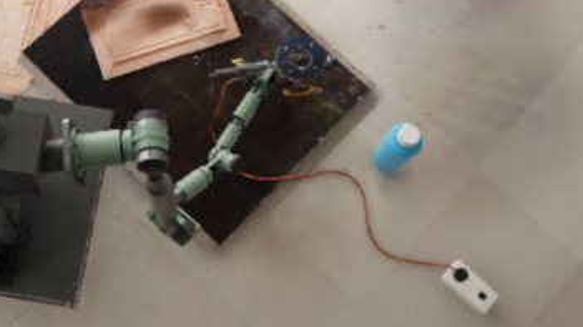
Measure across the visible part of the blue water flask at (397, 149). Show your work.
Actual size ≈ 11.1 cm
Opposite edges: (383, 138), (411, 160)
Size in pixels = sqrt((411 - 383)^2 + (160 - 138)^2) = 36 px
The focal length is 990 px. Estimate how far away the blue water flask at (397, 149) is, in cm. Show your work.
Distance = focal length * actual size / size in pixels = 990 * 11.1 / 36 = 305.2 cm
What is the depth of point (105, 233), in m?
3.221
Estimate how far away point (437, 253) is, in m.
3.255
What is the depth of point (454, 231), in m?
3.285
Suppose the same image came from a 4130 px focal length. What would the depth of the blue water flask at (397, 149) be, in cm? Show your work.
Distance = focal length * actual size / size in pixels = 4130 * 11.1 / 36 = 1273.4 cm
